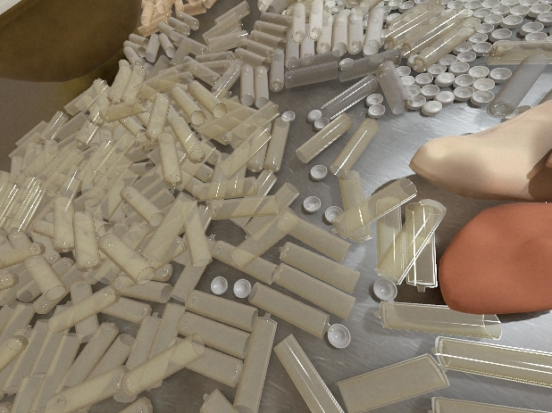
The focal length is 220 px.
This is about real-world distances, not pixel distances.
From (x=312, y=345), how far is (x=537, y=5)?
12.80 inches

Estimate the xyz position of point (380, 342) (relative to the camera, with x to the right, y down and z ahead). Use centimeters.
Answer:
(5.8, 7.9, 13.0)

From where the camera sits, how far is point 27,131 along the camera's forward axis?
1.083 feet

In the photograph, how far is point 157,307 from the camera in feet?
0.534

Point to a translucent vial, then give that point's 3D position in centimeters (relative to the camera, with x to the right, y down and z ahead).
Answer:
(332, 58), at (5.1, -13.9, 22.6)

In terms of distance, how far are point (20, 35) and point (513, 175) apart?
0.441m

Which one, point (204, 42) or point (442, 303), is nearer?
point (442, 303)

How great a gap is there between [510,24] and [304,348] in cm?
30.7

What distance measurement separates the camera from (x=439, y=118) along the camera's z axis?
188 mm

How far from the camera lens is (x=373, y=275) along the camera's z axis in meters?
0.146

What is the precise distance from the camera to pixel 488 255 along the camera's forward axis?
0.373ft

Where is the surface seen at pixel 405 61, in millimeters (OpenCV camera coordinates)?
(115, -131, 222)

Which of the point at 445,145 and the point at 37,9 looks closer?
the point at 445,145

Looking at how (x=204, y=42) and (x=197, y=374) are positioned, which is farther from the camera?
(x=204, y=42)

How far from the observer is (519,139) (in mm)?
123

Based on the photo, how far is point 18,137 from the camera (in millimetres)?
328

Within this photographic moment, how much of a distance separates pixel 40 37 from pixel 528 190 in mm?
452

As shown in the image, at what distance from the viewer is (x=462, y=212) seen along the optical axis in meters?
0.153
